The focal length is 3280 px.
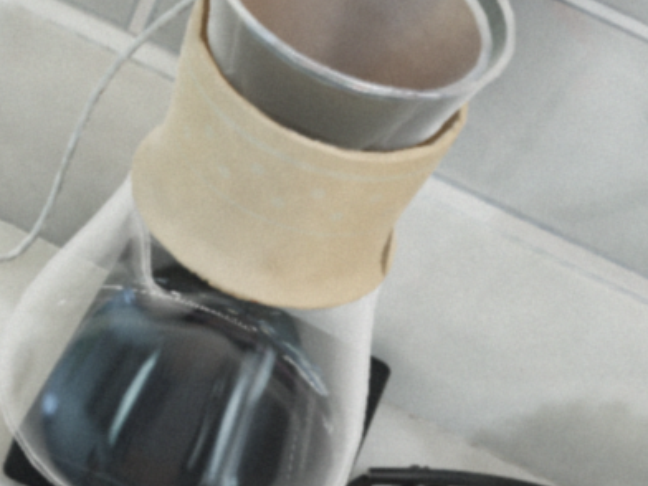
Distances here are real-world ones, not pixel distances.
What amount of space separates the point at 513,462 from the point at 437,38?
0.827ft

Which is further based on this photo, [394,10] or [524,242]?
[524,242]

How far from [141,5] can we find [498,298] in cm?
18.0

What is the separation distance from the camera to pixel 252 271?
112.3cm

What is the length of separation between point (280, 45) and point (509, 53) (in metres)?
0.086

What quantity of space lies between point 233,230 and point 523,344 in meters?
0.210

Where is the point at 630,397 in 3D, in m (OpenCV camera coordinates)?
(0.121, 0.061, 1.291)

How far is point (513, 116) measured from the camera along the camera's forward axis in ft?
4.089

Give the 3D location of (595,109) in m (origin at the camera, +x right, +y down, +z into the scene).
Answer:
(0.102, -0.050, 1.235)

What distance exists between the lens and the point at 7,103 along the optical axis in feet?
4.239

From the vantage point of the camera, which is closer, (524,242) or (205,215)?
(205,215)

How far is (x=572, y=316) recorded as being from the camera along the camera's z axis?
4.188 ft

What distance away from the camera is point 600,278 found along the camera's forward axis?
4.146 ft

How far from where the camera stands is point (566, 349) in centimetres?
128.7

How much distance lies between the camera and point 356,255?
1.132 m

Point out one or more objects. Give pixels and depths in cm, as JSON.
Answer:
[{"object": "glass coffee maker", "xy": [281, 400], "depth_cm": 115.5}]

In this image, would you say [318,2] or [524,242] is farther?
[524,242]

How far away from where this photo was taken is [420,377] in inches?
51.74
